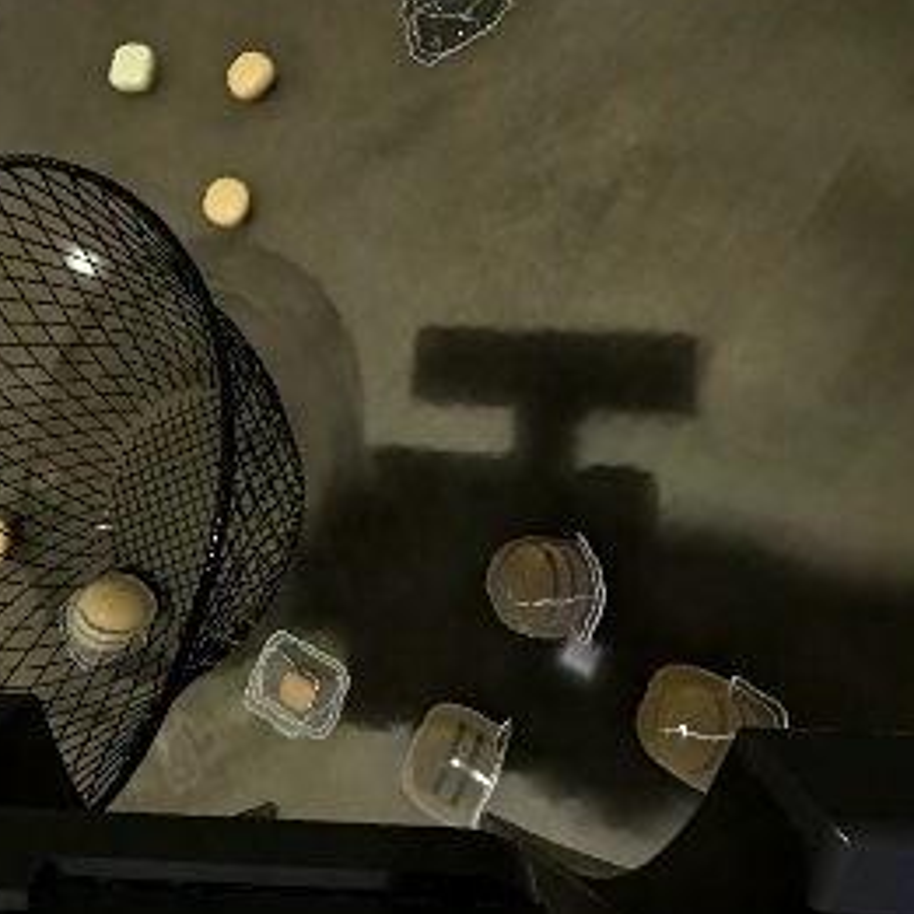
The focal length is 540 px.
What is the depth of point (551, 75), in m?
0.225
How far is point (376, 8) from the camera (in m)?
0.255
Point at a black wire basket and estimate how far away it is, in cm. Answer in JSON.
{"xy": [218, 337], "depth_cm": 12.7}
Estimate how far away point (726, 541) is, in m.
0.185
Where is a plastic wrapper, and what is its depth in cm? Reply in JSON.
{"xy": [446, 15], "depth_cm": 22.7}
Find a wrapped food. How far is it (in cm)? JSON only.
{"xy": [92, 628], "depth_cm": 21.9}
